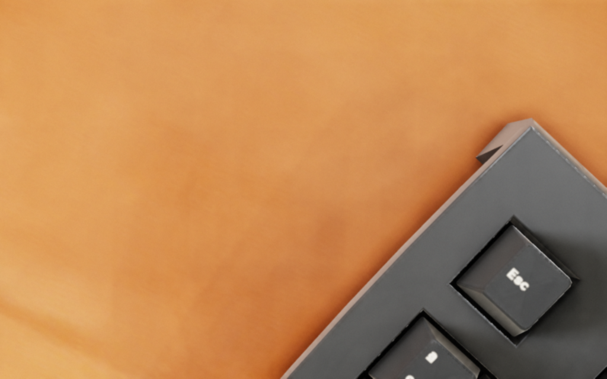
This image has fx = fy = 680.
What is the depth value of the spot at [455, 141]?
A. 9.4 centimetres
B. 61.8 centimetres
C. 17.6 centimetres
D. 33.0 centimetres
C
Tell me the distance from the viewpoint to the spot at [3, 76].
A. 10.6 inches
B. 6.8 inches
B
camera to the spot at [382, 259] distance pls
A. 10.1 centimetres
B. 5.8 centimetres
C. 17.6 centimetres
C
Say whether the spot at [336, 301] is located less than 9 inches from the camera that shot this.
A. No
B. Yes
B
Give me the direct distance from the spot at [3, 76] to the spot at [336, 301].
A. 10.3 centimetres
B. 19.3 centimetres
A
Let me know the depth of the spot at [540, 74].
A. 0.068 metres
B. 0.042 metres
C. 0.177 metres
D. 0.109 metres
C
